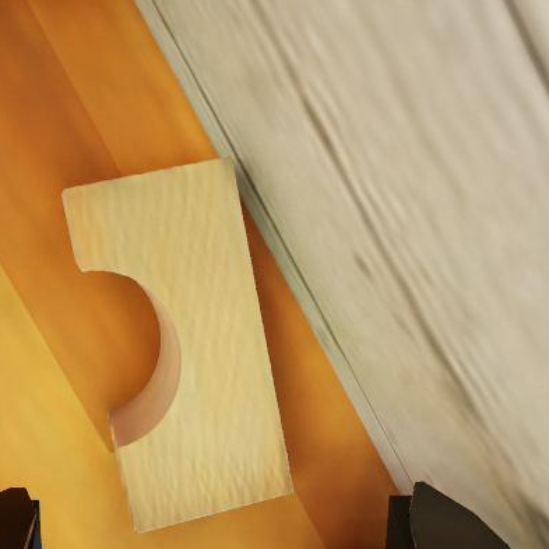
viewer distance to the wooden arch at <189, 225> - 0.154 m
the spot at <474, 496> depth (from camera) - 0.146 m
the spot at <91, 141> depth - 0.177 m
